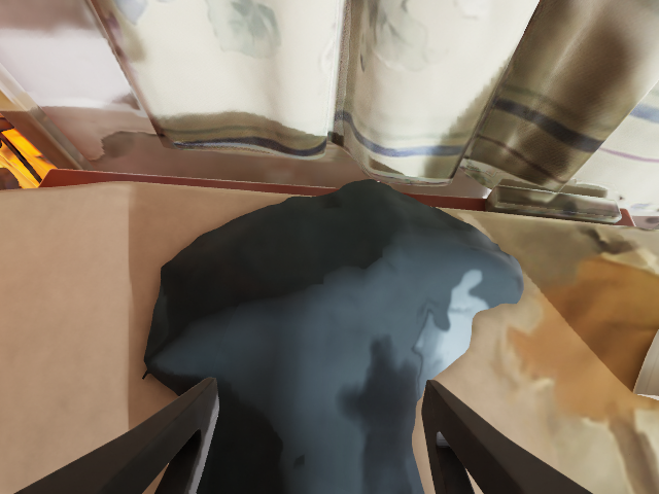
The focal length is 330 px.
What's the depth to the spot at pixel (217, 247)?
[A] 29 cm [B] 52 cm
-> [A]
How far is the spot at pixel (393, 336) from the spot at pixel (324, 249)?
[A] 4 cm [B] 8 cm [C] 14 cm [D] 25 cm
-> [B]
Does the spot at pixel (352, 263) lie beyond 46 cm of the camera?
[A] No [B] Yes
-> [A]
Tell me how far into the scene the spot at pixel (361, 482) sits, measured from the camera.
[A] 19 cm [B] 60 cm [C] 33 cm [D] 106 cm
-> [A]
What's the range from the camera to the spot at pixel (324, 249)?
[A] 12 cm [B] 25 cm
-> [B]
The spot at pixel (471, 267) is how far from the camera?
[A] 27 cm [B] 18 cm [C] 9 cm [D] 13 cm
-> [A]
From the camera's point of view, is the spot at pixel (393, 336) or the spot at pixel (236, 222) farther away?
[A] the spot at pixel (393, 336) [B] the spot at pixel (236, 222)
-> [B]
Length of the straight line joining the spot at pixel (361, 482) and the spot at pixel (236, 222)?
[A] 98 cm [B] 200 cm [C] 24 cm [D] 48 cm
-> [C]
